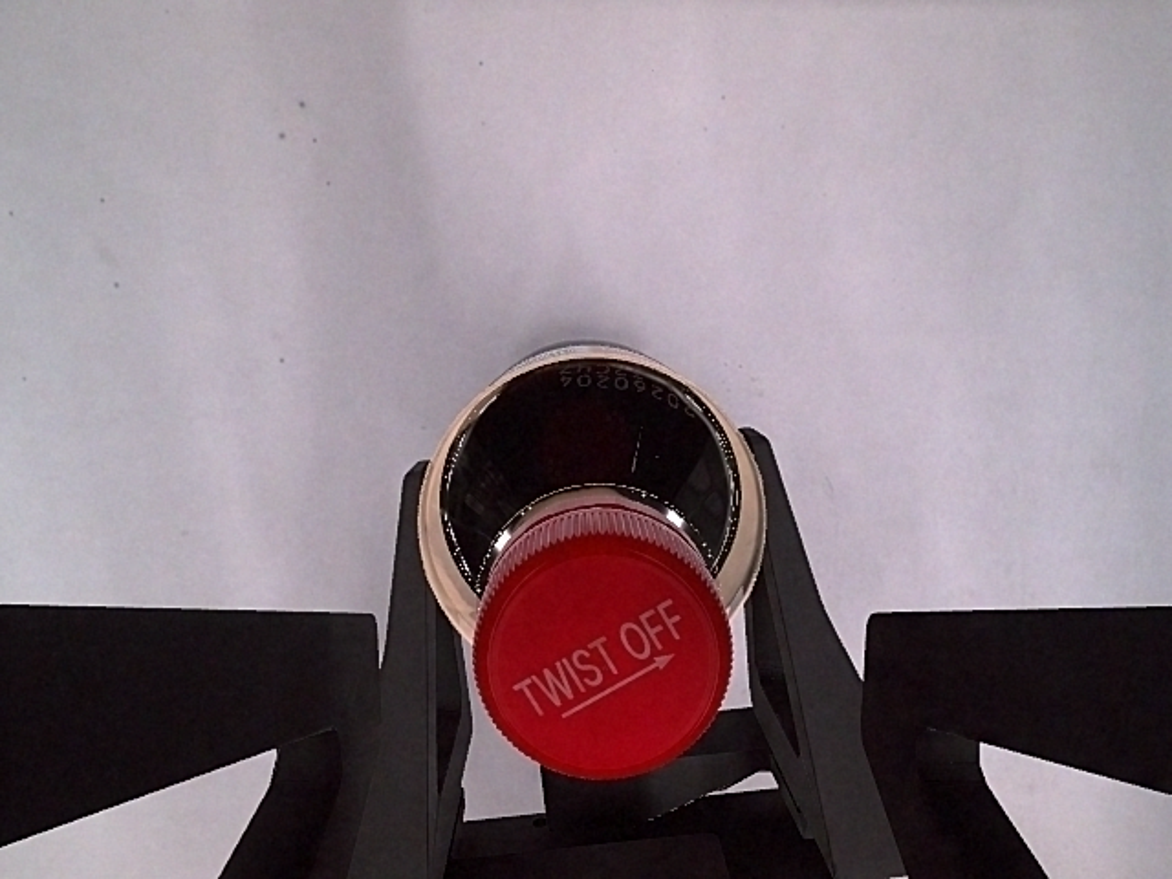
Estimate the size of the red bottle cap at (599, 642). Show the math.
Actual size ~ 3.0 cm
Edge pixels: (557, 516), (642, 772)
Size in the image = sqrt((642 - 557)**2 + (772 - 516)**2) = 270 px
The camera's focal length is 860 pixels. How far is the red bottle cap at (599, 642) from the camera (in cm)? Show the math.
Distance from the camera = focal length * actual size / size in the image = 860 * 3.0 / 270 = 9.6 cm
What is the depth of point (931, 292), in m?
0.249
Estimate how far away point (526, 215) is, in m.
0.244
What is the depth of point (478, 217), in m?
0.244
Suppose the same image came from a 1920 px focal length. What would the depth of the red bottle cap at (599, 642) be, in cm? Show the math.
Distance from the camera = focal length * actual size / size in the image = 1920 * 3.0 / 270 = 21.3 cm
